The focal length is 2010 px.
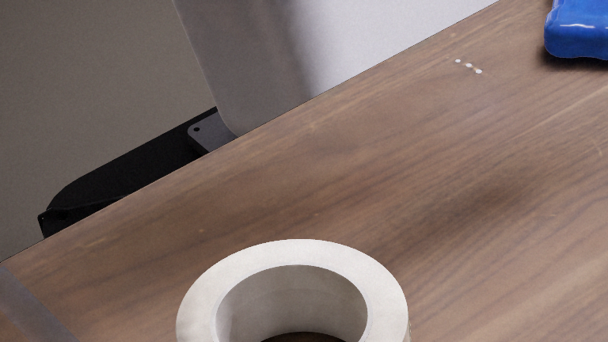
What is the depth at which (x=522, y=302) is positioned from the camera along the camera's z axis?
1.072m

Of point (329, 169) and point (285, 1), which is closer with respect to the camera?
point (329, 169)

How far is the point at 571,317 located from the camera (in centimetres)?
106.0

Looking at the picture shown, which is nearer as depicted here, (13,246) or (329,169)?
(329,169)

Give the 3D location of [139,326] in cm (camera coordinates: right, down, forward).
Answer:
(-8.8, 8.3, 107.9)

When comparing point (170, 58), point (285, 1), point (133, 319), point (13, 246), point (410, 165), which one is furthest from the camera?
point (170, 58)

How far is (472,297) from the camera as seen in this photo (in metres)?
1.077

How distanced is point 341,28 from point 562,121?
394 mm

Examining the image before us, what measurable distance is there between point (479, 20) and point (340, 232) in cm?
20.8

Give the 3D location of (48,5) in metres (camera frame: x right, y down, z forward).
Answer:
(-0.355, -0.230, 2.798)

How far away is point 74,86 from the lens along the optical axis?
2656mm

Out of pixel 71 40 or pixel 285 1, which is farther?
pixel 71 40

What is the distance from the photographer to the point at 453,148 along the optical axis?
1170 millimetres

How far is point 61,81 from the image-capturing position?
8.750 ft

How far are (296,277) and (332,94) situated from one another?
204 mm

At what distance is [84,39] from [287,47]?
1221 mm

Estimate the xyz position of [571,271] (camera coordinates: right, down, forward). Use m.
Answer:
(0.144, 0.054, 1.086)

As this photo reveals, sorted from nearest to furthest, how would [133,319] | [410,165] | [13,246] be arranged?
1. [133,319]
2. [410,165]
3. [13,246]

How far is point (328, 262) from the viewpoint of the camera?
1.034 metres

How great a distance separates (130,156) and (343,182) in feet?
3.054

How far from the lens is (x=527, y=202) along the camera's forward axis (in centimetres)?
113.1

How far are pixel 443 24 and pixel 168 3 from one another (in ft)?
4.039

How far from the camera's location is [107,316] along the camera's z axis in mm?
1087
